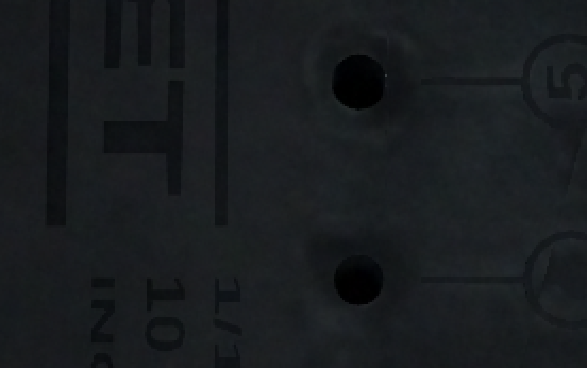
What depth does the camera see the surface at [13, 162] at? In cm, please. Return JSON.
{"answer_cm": 8.9}
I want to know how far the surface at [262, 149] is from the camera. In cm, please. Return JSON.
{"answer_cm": 8.9}
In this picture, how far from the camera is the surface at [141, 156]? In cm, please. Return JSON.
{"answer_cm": 8.9}
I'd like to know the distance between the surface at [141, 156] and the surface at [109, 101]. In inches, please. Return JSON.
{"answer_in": 0.2}
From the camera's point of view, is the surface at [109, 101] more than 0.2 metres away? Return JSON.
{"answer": false}
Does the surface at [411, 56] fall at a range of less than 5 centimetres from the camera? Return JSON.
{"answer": false}
